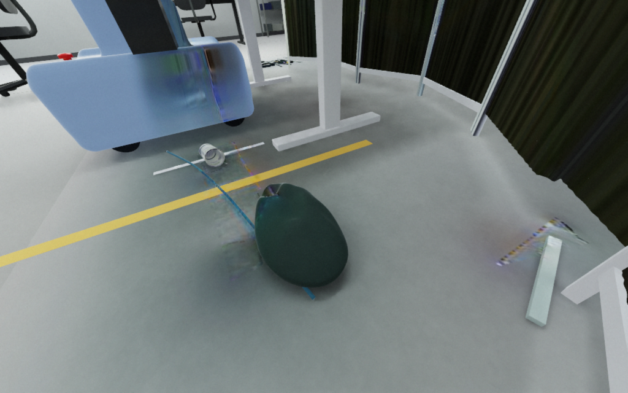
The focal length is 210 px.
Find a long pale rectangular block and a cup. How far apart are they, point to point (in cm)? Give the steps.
Long pale rectangular block: pixel (537, 303), depth ≈ 38.0 cm
Cup: pixel (214, 159), depth ≈ 85.6 cm
Gap across the image ≈ 87.2 cm
Depth gap = 85.6 - 38.0 = 47.6 cm
Total distance = √(gap across the image² + depth gap²) = √(87.2² + 47.6²) = 99.3 cm
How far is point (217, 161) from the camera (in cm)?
84.0
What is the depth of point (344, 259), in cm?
43.1
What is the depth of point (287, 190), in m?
0.503
